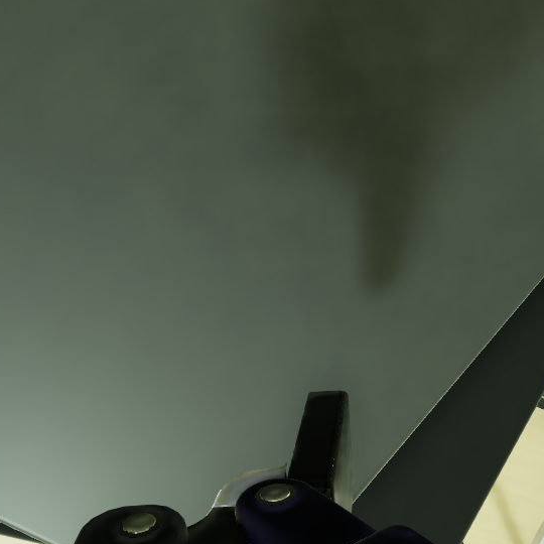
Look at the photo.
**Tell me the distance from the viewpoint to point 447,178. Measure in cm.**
17.8 cm.

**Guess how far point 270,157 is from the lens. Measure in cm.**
17.3 cm.

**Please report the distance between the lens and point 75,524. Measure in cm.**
19.0 cm.

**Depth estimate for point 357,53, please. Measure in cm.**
16.9 cm.

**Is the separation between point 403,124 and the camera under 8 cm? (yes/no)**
No.

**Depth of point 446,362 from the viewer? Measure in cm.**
19.1 cm.

